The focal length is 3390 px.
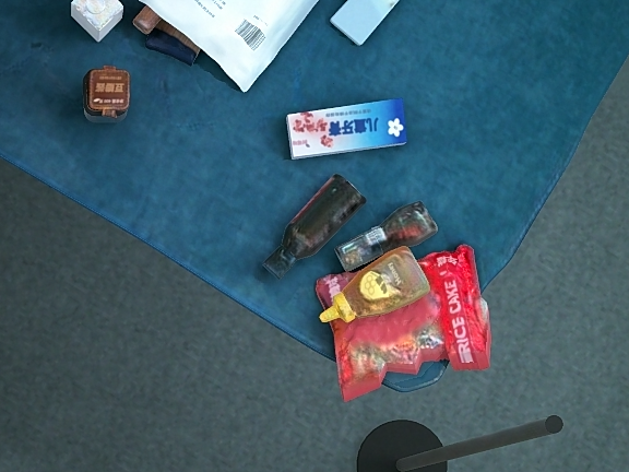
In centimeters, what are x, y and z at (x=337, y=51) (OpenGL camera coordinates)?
(3.1, 24.4, -450.0)

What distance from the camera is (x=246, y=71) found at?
4.466 meters

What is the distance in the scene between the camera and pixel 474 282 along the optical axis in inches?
176.13

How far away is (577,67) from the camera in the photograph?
4.522m

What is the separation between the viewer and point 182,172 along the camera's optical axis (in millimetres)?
4474

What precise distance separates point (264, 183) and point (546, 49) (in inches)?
16.41

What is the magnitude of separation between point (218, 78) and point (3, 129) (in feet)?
0.957

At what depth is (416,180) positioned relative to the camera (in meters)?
4.496

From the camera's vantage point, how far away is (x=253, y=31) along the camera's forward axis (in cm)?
444.8

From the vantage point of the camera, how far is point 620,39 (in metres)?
4.529

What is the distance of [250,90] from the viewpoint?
14.726ft

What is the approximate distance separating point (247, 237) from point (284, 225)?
0.052 meters

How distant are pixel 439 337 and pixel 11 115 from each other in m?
0.634

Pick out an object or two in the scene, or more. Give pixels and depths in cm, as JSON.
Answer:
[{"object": "dark spice bottle", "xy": [404, 223], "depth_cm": 444.1}, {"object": "dark canister", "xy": [102, 82], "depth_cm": 435.4}, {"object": "honey bottle", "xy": [384, 293], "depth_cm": 441.3}]

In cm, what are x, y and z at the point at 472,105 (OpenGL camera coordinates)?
(21.0, 17.3, -450.8)
